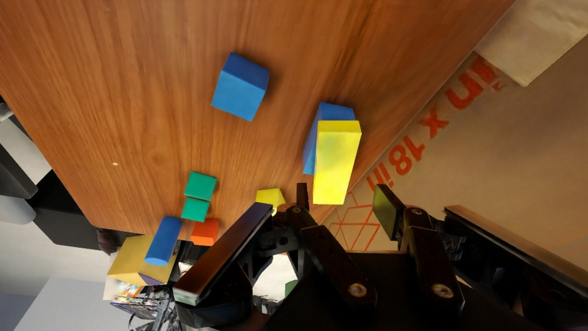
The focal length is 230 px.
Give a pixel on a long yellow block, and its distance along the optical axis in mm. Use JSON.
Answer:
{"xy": [334, 166], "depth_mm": 184}

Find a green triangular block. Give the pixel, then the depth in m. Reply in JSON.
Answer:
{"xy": [205, 187], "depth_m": 0.266}

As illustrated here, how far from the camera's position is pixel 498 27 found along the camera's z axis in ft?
0.543

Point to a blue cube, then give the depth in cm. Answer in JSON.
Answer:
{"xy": [239, 102], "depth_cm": 15.9}

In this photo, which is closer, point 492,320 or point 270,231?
point 492,320

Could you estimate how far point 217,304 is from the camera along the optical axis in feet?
0.228

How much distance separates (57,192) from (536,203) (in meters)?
1.533

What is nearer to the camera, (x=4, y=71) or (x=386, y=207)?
(x=386, y=207)

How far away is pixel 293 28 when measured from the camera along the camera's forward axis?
0.151 m

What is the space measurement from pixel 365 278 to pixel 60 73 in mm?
252

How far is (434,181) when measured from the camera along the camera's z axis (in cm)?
20.7

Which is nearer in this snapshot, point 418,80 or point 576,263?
point 576,263

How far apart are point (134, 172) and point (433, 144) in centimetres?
31.6

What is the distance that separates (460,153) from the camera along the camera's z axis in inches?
7.38

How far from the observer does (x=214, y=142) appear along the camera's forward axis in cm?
22.9

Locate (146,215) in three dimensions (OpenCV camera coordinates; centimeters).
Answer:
(-21.6, 7.3, 34.1)

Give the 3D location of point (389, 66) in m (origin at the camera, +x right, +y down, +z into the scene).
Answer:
(0.069, -0.071, 0.168)

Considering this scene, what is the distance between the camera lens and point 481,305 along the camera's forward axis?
0.073m

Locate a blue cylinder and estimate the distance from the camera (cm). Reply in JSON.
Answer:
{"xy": [161, 243], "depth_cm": 31.4}

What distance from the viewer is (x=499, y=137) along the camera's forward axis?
0.537 ft

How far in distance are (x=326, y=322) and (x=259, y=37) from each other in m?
0.162
